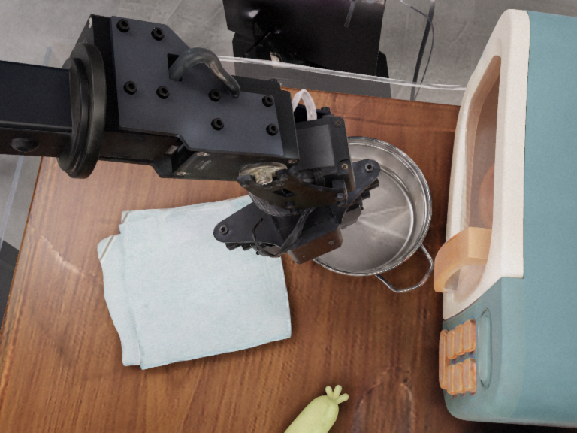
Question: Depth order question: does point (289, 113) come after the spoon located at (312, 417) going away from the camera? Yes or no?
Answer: No

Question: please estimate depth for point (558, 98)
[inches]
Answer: 14.3 inches

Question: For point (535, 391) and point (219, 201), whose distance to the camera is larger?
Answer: Point (219, 201)

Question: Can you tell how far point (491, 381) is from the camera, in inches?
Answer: 13.4 inches

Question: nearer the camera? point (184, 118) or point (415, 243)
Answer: Point (184, 118)

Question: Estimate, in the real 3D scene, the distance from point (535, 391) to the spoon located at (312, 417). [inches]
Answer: 6.5 inches

